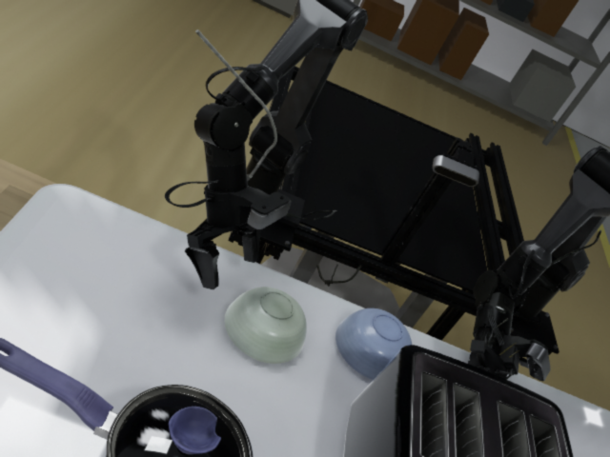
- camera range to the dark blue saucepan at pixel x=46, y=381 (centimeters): 73
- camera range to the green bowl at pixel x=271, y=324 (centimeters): 98
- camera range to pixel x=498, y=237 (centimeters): 161
